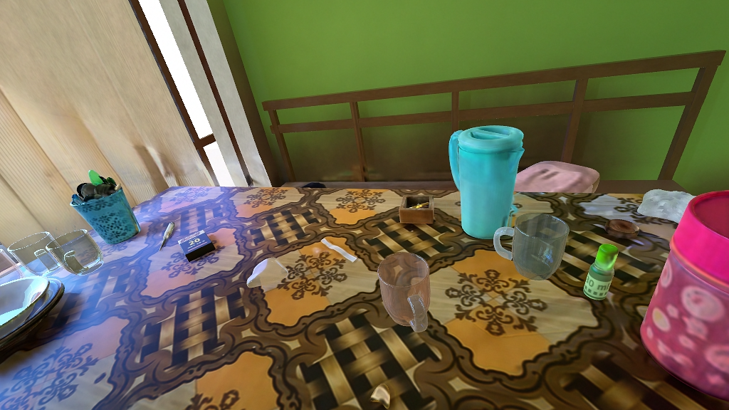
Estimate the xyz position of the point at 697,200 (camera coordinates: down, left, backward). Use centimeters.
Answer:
(-0.5, -35.2, -30.7)

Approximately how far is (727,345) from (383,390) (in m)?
0.353

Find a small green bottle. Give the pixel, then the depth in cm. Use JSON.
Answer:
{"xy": [594, 277], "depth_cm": 42.3}

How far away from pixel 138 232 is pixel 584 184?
158.5 cm

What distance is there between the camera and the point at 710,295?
10.95 inches

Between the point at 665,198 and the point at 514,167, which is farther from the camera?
the point at 665,198

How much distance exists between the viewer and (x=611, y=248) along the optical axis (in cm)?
40.2

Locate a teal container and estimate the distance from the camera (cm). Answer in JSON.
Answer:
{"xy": [109, 221], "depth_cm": 77.9}

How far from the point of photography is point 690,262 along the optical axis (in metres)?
0.287

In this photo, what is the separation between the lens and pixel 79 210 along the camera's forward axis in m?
0.745

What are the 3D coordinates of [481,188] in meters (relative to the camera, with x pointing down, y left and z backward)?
(-0.030, -0.217, -0.538)

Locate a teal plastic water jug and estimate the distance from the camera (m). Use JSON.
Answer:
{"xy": [470, 176], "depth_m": 0.540}

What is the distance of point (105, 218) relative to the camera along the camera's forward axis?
76.9 cm

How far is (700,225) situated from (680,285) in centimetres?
7.2

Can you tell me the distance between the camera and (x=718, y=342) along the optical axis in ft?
0.938

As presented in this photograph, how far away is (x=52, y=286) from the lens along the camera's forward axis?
60.9cm

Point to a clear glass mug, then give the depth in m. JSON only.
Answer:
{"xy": [402, 307], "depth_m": 0.412}

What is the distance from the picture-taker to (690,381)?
32.2cm

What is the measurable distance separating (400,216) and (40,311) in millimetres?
723

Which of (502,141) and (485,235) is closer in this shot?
(502,141)
